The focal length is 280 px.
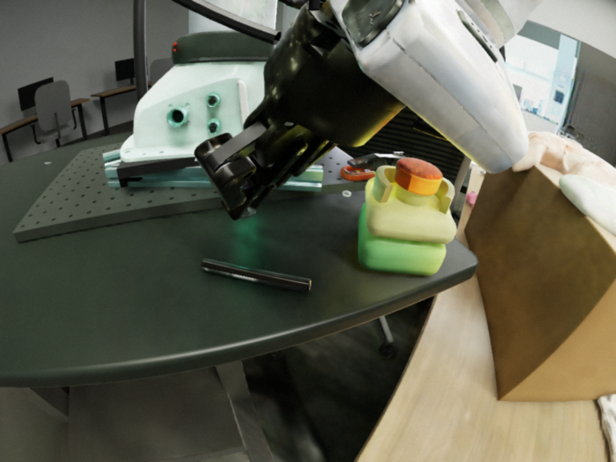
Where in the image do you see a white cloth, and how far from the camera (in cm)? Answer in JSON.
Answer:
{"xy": [589, 198], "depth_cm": 20.8}

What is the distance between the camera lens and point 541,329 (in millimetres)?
258

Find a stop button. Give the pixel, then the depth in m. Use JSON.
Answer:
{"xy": [393, 242], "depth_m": 0.213}

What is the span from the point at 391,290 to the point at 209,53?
298mm

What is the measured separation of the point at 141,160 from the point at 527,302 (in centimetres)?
53.3

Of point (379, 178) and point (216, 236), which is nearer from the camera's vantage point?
point (379, 178)

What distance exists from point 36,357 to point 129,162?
231mm

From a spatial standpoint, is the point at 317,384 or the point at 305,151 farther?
the point at 317,384

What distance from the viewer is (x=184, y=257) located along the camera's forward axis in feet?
0.756

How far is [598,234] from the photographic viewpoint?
18.9 centimetres

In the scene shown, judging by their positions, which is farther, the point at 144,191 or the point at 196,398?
the point at 196,398

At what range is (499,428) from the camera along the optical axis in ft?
0.847

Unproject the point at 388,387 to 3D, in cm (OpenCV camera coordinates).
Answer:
(32.6, 63.4, 100.2)

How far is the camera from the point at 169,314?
180 mm

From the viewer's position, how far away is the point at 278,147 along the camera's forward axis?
15.0 cm

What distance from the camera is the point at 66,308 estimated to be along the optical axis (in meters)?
0.163

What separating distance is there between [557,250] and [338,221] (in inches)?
11.46

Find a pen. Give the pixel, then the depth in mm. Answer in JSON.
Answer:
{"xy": [205, 264], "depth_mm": 213}

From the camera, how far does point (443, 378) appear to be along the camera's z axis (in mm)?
336

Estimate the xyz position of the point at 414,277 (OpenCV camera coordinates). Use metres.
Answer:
(0.093, 0.040, 0.233)
